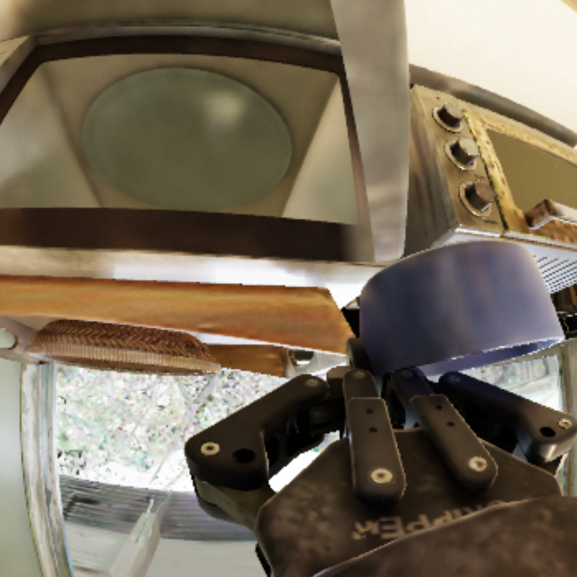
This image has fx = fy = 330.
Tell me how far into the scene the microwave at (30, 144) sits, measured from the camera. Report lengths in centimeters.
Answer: Approx. 28.9 centimeters.
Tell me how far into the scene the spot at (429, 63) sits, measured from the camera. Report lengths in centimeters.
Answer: Approx. 35.1 centimeters.
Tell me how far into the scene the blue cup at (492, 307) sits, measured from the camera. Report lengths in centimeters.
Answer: Approx. 10.6 centimeters.
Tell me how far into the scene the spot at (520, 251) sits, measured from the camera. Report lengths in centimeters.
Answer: Approx. 11.9 centimeters.
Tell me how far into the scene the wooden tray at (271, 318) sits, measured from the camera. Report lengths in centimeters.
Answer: Approx. 26.0 centimeters.
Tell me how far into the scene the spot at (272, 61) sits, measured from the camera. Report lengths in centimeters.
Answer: Approx. 31.1 centimeters.
